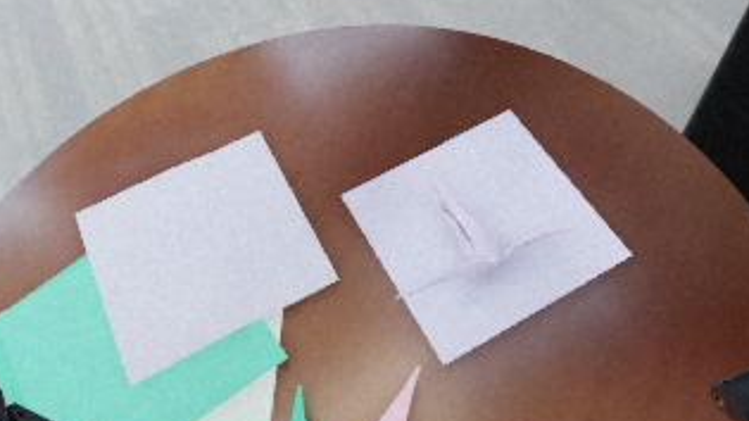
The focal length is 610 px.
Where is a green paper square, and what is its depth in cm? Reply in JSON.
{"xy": [72, 315], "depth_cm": 40.5}
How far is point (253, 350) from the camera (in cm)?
38.5
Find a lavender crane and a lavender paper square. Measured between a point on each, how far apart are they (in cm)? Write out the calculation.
Lavender crane: pixel (471, 241), depth ≈ 39.4 cm
Lavender paper square: pixel (184, 267), depth ≈ 41.3 cm
Gap in the image plane ≈ 19.5 cm
Depth gap = 41.3 - 39.4 = 1.9 cm
Straight-line distance = √(gap in the image plane² + depth gap²) = √(19.5² + 1.9²) = 19.6 cm
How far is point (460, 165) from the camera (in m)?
0.44
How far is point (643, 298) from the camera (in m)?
0.39
